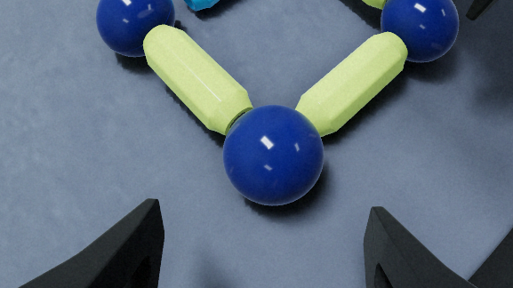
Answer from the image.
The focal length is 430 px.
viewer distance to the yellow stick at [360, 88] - 6.2 in
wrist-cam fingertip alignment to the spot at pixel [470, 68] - 3.7 in to the right and 0.0 in up
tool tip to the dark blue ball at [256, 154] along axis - 1.0 in
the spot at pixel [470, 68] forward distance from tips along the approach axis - 3.6 in
